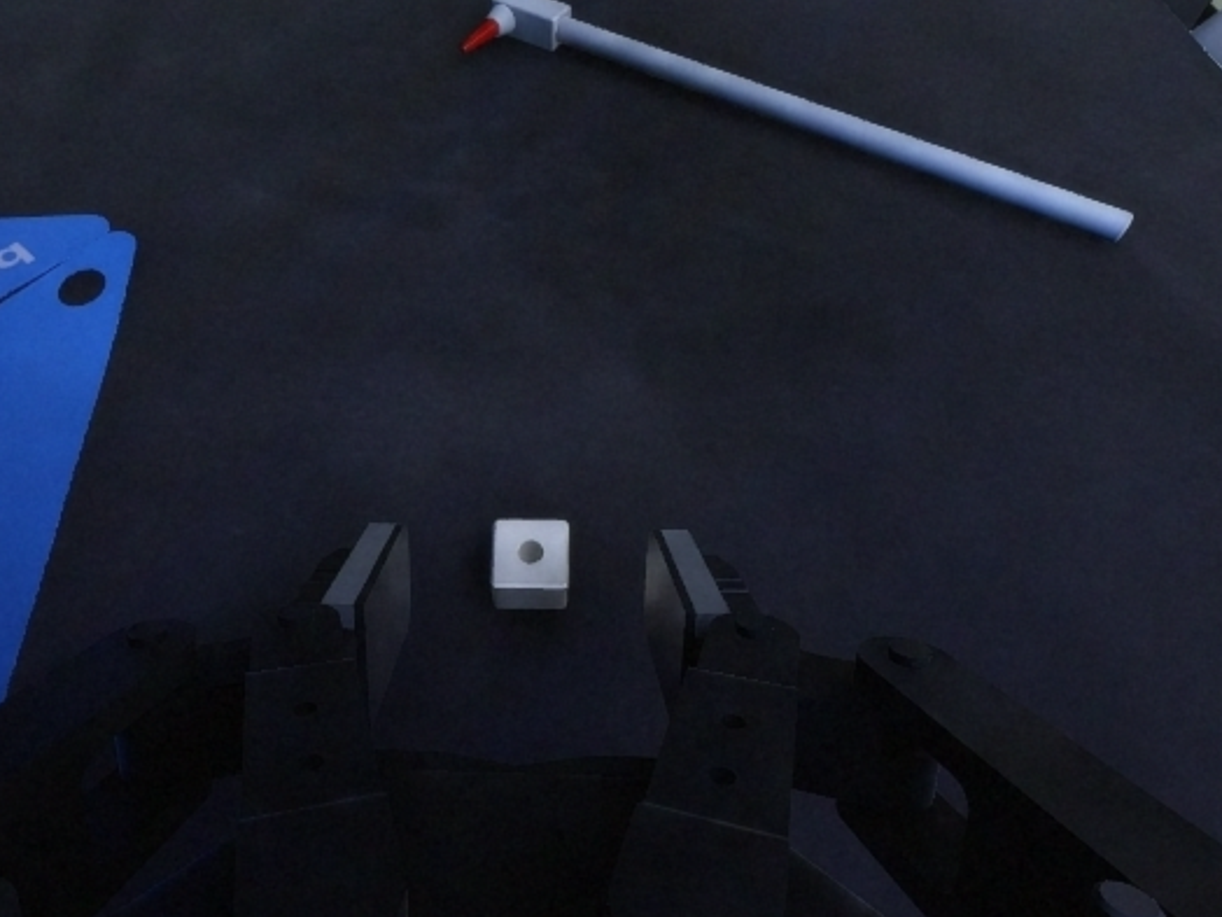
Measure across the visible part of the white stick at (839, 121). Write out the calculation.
Physical size ~ 19.7 cm
Edge pixels: (485, 18), (1037, 179)
Apparent size = sqrt((1037 - 485)**2 + (179 - 18)**2) = 575 px
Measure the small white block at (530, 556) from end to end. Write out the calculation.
Physical size ~ 1.9 cm
Edge pixels: (530, 520), (530, 608)
Apparent size = 608 - 520 = 88 px
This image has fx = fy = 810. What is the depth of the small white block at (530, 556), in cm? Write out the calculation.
Distance from the camera = focal length * physical size / apparent size = 810 * 1.9 / 88 = 17.5 cm
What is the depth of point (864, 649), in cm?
10.6
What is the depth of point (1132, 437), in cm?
20.4
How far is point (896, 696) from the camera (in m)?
0.10
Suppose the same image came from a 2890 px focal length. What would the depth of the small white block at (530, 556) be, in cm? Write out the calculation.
Distance from the camera = focal length * physical size / apparent size = 2890 * 1.9 / 88 = 62.4 cm
